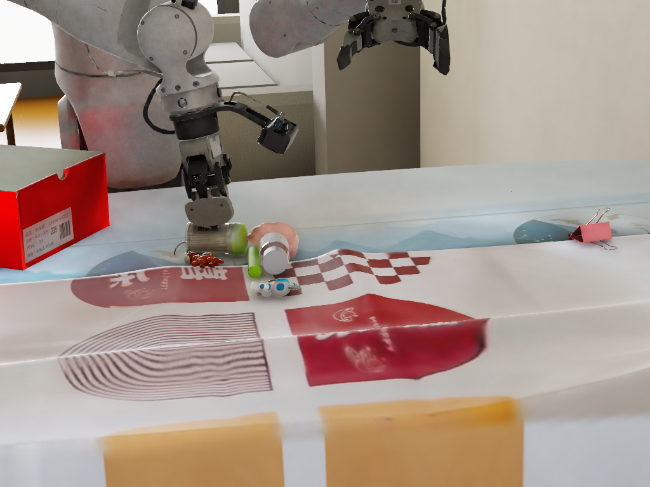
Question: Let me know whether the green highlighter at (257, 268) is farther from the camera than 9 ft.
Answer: No

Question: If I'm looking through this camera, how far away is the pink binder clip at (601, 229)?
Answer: 4.6 ft

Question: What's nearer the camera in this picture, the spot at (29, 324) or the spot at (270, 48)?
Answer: The spot at (29, 324)

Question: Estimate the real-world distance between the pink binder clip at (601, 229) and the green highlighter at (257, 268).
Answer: 1.5 ft

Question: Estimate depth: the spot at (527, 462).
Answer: 3.2 ft

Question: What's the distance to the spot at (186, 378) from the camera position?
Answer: 3.4 ft

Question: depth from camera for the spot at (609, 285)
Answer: 4.2 ft

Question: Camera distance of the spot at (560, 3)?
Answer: 7.2 ft

